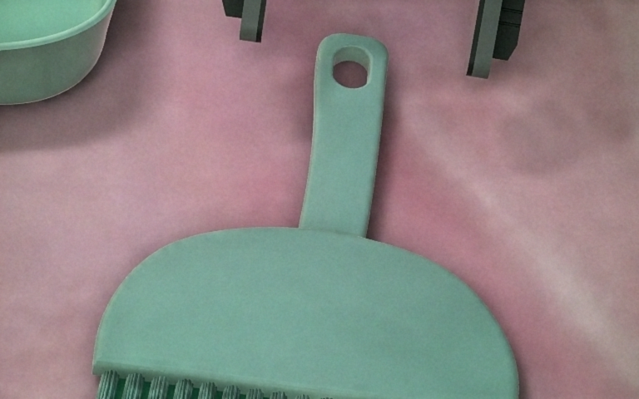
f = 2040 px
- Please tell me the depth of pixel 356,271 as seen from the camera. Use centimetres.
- About 59.1 cm
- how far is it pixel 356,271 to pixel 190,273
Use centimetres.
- About 4.8 cm
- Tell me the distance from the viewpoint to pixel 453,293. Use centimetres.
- About 59.0 cm
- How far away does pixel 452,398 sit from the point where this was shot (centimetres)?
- About 57.0 cm
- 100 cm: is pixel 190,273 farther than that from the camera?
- Nope
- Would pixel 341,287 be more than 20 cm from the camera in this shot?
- Yep
